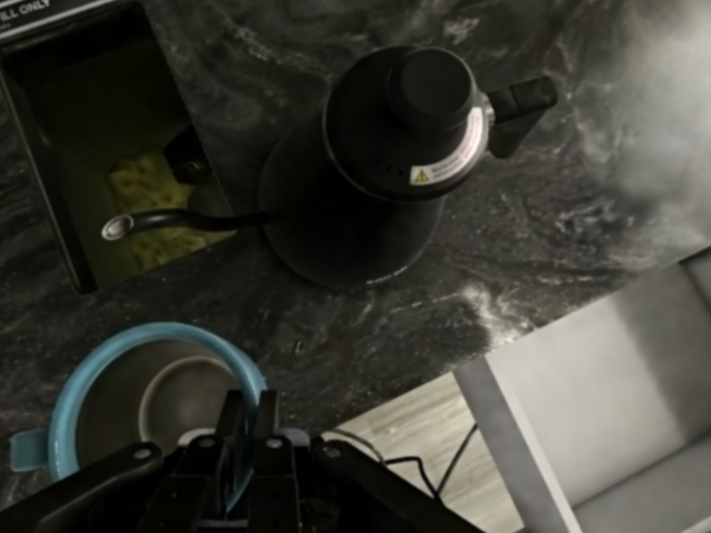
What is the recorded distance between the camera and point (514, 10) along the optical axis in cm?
42.1

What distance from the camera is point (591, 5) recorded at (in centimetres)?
44.0

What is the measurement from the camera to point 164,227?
0.197m

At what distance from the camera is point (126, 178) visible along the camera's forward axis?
35.31 inches

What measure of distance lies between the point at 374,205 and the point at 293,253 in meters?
0.107

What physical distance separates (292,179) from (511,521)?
1347 mm

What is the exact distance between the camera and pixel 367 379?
0.347 m

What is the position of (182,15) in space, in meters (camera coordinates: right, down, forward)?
(-0.164, -0.234, 0.345)

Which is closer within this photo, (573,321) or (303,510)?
(303,510)

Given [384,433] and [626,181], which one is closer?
[626,181]

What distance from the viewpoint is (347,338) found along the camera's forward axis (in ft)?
1.138

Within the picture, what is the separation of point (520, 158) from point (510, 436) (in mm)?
292

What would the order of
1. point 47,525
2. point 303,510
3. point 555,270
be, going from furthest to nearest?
point 555,270 → point 303,510 → point 47,525

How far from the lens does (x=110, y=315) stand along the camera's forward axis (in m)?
0.304

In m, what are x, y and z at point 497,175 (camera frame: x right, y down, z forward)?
(0.122, -0.084, 0.395)

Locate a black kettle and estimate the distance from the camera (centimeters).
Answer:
[304, 206], 25.3 centimeters

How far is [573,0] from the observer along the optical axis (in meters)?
0.437

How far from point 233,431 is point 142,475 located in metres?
0.032
